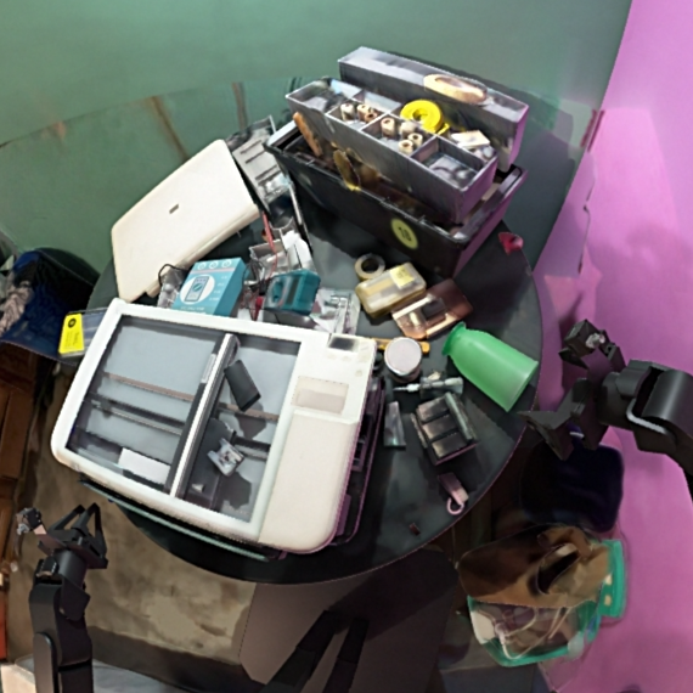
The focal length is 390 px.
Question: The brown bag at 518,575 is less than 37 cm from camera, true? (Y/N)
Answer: N.

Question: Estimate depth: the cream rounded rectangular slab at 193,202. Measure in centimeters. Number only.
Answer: 70.5

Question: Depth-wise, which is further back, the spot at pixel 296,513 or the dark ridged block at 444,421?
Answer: dark ridged block at 444,421

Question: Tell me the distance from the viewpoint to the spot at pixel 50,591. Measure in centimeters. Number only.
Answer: 31.5

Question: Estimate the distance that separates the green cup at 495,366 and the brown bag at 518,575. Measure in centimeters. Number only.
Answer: 54.5

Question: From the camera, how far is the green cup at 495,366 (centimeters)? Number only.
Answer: 48.7

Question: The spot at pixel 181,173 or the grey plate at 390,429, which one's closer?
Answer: grey plate at 390,429

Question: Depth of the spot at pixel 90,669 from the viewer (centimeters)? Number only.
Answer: 30.0

